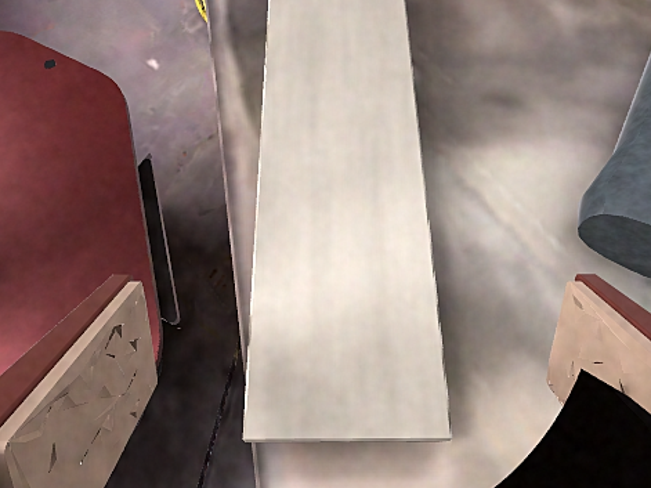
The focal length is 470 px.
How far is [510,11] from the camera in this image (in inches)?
6.64

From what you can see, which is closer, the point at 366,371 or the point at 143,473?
the point at 366,371

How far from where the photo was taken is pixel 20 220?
445mm

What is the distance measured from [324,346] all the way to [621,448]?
0.09 m

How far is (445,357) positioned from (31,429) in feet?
0.30

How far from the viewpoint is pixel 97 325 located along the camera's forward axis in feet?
0.23

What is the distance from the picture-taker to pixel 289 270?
0.12m

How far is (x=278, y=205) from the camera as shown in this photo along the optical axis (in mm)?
122

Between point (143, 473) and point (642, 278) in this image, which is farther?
point (143, 473)

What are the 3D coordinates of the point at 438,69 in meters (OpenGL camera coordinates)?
(0.038, 0.059, -0.158)

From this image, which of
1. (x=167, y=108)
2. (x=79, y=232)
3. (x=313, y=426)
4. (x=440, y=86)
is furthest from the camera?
(x=167, y=108)

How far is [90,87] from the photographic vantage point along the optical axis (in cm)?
51.2

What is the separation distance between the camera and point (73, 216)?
44.7 cm

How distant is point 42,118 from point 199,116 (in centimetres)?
32.4

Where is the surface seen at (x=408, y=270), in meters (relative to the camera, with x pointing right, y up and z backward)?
(0.020, -0.006, -0.115)

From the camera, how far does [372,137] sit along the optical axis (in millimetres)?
131

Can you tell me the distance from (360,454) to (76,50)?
97.0cm
